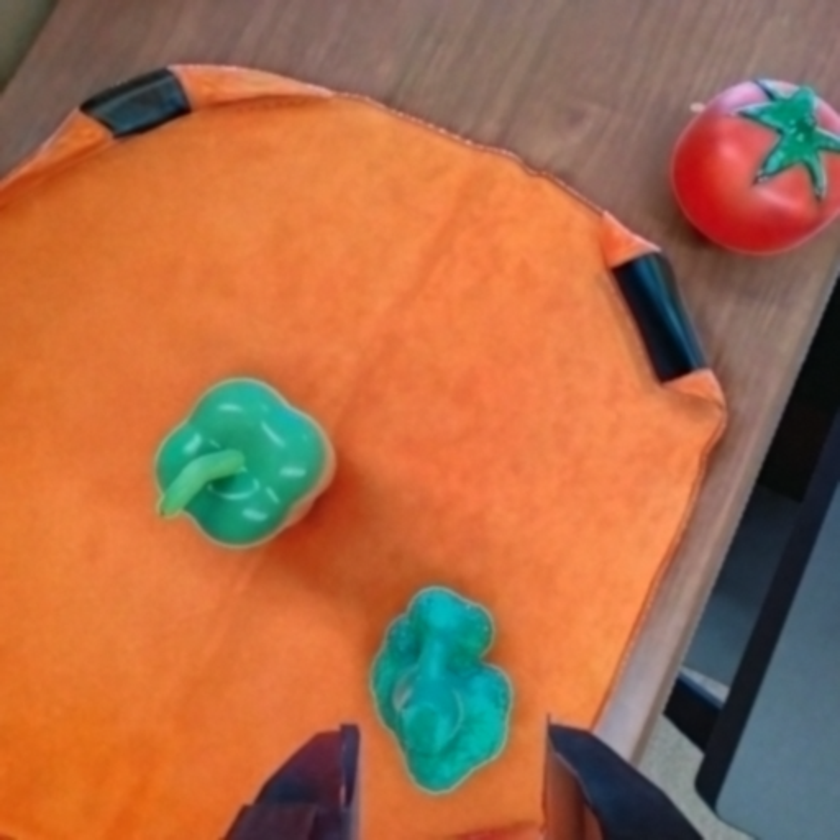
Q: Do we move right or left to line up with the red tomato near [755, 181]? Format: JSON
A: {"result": "right"}
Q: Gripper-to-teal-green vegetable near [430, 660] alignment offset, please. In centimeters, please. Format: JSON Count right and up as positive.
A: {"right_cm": -0.3, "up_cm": 1.4}
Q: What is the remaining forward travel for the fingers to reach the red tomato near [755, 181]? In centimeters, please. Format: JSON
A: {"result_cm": 2.5}
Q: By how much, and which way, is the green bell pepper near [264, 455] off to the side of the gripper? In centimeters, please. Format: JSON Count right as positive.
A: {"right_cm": -5.0}
